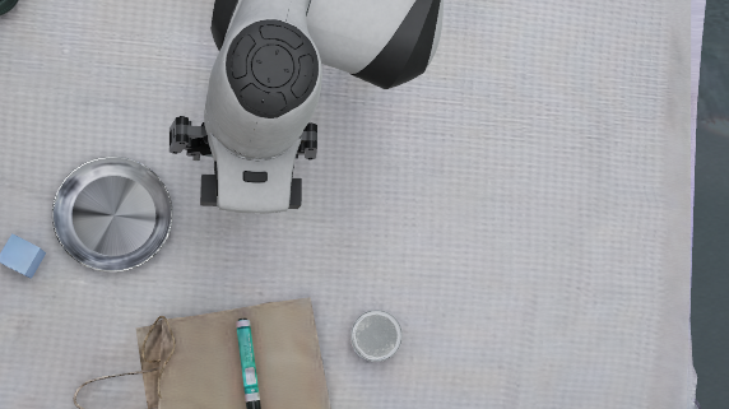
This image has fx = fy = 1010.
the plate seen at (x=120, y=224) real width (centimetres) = 13.8
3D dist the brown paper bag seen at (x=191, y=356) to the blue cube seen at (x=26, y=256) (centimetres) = 21.6
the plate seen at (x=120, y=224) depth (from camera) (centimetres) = 119.6
